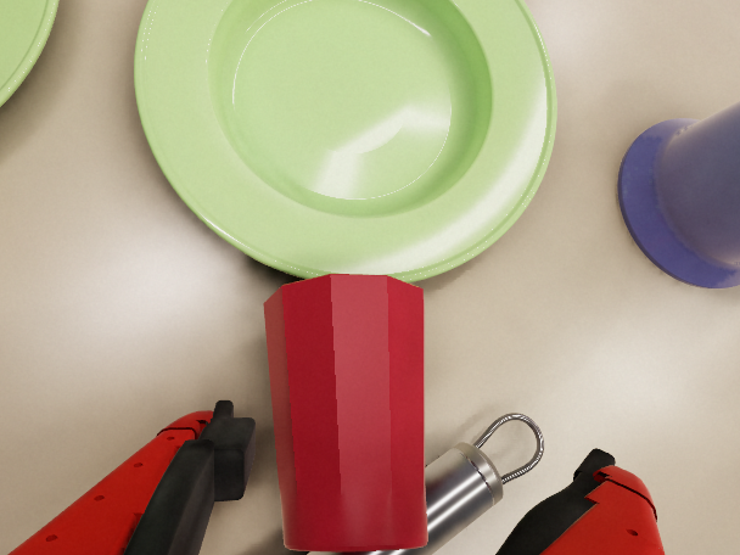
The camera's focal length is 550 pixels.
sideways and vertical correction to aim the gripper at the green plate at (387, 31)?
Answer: right 0.022 meters, up 0.095 meters
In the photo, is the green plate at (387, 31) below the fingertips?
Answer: no
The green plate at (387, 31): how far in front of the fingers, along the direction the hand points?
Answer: 0.080 meters
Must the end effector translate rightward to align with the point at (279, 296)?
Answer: no
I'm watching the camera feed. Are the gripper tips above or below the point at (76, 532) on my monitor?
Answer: above
